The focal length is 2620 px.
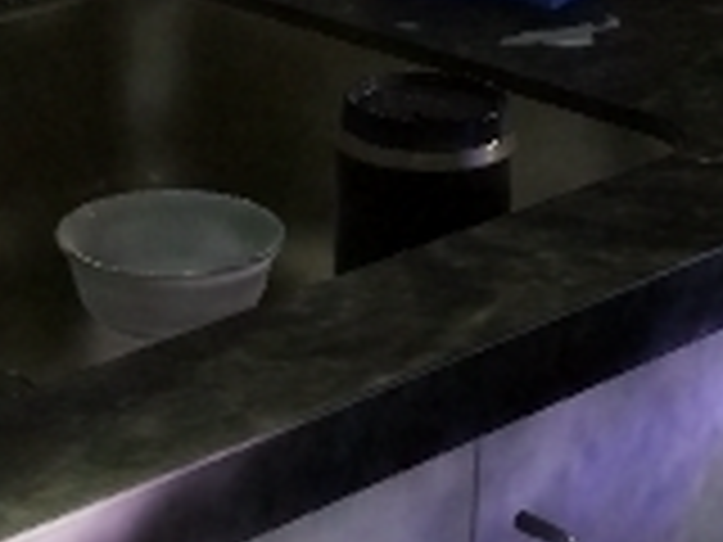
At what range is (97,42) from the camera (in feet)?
4.802

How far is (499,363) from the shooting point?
1006mm

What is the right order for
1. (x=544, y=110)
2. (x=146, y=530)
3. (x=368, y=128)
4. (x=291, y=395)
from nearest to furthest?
(x=146, y=530) < (x=291, y=395) < (x=368, y=128) < (x=544, y=110)

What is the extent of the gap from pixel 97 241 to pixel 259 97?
0.130 meters

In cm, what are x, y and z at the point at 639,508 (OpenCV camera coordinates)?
(11.8, 10.1, 112.7)

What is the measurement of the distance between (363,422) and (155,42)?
0.564 meters

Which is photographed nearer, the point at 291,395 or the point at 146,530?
the point at 146,530

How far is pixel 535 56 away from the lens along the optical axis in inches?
52.68

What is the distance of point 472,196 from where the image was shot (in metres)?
1.197

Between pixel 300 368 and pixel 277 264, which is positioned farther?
pixel 277 264

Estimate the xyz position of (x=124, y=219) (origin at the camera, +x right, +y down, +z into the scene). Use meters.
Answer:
(-0.127, -0.028, 1.395)

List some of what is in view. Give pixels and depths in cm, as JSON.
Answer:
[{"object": "white bowl", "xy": [205, 241], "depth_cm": 140.4}]

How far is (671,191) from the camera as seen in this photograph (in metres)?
1.159

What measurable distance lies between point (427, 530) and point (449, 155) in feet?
0.746

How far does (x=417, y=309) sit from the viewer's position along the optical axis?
1.026 m

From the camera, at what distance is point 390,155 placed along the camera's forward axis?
118.8cm

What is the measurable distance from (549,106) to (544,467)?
0.943 ft

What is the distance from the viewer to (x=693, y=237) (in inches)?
43.68
